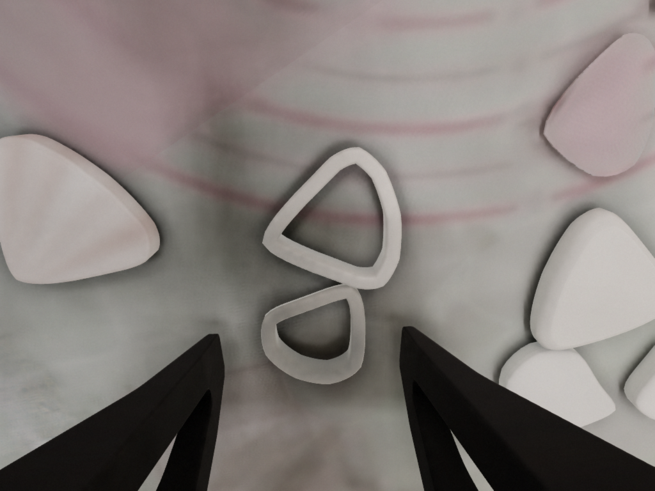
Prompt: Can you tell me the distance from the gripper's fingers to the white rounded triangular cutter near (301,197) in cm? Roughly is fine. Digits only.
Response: 4

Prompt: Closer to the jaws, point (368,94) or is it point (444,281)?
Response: point (444,281)

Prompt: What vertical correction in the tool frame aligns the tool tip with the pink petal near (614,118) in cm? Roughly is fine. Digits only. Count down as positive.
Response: -6

